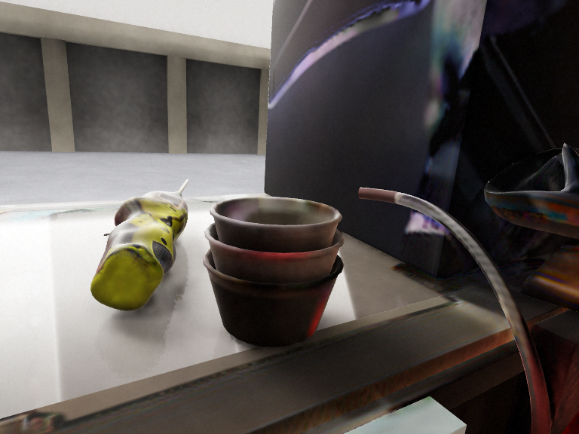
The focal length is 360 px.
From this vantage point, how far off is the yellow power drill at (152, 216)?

Around 12 inches

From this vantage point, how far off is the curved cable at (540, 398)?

Around 9 inches

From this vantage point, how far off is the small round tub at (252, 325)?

Around 8 inches

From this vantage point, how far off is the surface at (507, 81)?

Around 12 inches

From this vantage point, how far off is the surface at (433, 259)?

Around 13 inches

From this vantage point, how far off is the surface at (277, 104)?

Around 24 inches

